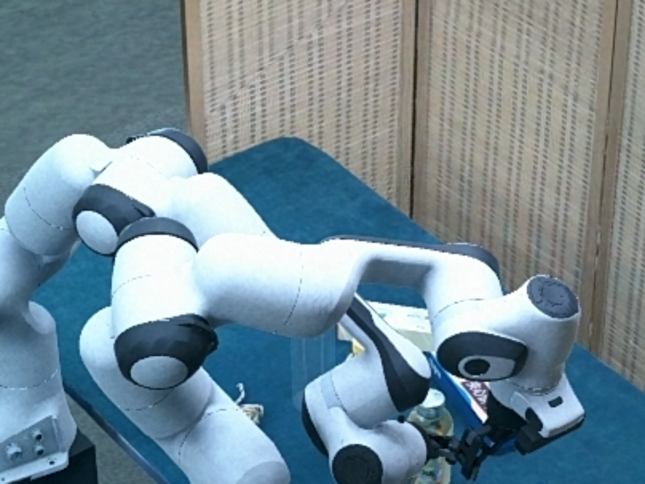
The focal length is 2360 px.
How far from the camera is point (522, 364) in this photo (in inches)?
114.03

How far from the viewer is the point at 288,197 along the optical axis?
410.0 centimetres

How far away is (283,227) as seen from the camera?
4029 mm

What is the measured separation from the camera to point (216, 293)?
2.747 m

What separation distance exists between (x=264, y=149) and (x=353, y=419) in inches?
45.78

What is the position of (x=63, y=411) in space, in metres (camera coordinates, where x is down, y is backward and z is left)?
(0.253, -3.539, 0.388)

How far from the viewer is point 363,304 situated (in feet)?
10.257

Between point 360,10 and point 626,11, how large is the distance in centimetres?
58.2

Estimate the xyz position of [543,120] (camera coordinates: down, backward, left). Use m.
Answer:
(-0.215, -4.188, -0.392)

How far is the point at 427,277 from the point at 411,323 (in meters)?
0.818

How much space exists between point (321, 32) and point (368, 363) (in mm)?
1244

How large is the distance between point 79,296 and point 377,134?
2.688ft

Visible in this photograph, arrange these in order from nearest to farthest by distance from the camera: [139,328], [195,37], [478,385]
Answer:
[139,328]
[478,385]
[195,37]

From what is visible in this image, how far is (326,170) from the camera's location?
4165 millimetres

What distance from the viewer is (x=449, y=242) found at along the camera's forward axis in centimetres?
456.5

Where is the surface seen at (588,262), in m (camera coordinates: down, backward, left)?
(0.037, -4.239, -0.478)

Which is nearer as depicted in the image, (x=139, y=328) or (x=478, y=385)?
(x=139, y=328)

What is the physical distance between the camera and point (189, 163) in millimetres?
3164

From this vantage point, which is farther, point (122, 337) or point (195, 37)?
point (195, 37)

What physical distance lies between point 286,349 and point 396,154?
847mm

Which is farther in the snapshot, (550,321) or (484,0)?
(484,0)

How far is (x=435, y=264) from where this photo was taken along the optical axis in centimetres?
293.2

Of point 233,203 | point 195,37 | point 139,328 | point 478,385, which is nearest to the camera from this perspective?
point 139,328
